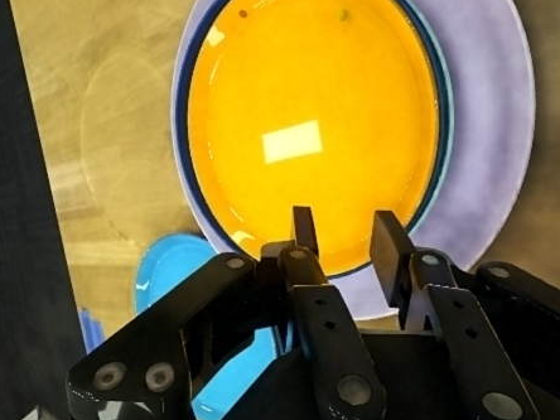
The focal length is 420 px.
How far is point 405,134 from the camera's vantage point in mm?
210

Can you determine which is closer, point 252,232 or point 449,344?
point 449,344

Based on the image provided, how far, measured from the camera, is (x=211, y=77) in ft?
0.940

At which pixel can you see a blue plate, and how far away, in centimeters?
(204, 27), 26.7 centimeters

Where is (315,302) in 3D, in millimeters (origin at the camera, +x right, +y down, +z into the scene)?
(8, 21, 98)

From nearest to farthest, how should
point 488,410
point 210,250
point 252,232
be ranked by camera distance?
1. point 488,410
2. point 252,232
3. point 210,250

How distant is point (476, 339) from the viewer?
0.290ft

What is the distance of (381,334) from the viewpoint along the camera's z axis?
9.9 cm

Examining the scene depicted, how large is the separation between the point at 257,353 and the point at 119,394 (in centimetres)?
27.5

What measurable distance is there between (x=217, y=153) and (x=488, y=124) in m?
0.173

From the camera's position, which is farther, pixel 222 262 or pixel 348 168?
pixel 348 168

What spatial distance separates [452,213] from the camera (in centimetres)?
22.8

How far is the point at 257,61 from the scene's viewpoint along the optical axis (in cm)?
26.0

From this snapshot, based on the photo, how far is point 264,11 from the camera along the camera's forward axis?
25.0 cm

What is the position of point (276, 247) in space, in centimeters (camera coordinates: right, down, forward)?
(-0.1, 1.3, 14.1)

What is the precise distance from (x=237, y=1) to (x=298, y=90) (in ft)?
0.221

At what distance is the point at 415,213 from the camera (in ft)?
0.676

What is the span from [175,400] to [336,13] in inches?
8.11
